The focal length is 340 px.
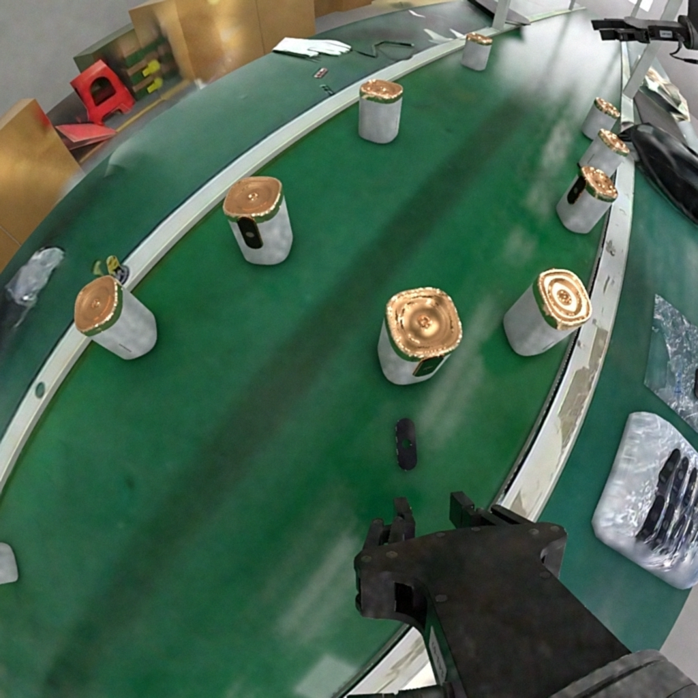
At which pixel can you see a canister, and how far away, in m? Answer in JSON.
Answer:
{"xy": [429, 329], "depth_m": 0.221}

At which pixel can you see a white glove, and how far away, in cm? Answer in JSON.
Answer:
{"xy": [298, 49], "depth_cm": 50.6}

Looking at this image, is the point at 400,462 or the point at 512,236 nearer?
the point at 400,462

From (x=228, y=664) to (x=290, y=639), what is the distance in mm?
68

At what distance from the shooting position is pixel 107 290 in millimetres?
234

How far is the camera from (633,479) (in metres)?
0.215

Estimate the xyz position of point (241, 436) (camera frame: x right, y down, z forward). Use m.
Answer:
(-0.089, 0.073, 0.266)

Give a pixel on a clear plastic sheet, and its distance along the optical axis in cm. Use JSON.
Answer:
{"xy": [669, 344], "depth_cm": 28.0}

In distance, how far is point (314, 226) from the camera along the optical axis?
13.37 inches

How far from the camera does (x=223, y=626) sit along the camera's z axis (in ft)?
0.678

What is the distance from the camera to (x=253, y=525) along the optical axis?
0.241 m

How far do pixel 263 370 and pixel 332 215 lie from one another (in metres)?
0.181

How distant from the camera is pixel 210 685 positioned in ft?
0.594

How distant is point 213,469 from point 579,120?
2.713 feet

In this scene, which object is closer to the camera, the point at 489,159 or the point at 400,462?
the point at 400,462

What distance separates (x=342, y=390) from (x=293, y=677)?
0.867ft

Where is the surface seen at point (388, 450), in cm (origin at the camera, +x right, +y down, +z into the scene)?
(3.1, 8.2, 26.3)

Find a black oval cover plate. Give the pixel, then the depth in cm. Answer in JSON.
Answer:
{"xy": [403, 433], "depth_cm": 26.4}

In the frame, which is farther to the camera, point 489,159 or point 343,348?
point 489,159

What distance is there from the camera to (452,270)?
0.321 meters

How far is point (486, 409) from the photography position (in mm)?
274
